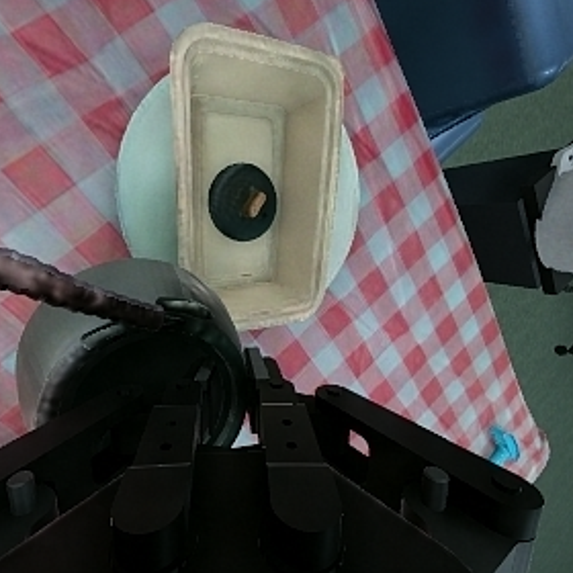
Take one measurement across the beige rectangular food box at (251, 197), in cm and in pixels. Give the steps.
Actual span: about 18.7 cm
Edge pixels: (245, 331), (259, 34)
Span in pixels = sqrt((259 - 245)^2 + (331 - 34)^2) = 297 px
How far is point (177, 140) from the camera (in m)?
0.195
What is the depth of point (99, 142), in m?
0.238
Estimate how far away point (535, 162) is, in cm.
47.6
